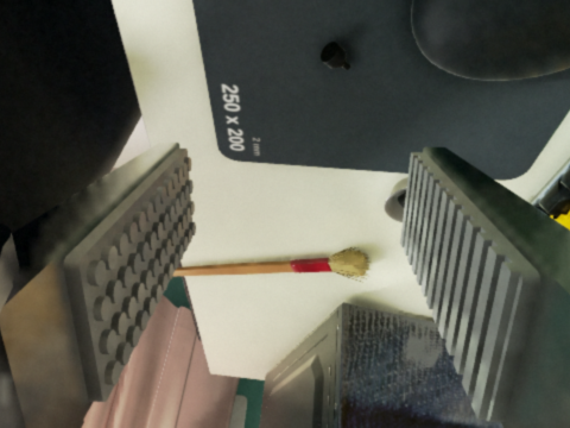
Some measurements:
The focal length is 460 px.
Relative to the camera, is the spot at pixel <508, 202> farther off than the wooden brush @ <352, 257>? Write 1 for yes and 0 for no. 0
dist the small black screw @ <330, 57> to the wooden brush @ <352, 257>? 8.0 in
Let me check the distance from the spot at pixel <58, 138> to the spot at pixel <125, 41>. 3.1 in
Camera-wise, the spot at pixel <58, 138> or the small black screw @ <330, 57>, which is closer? the small black screw @ <330, 57>
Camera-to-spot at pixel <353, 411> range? 16.4 in
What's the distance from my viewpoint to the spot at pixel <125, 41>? 9.5 in
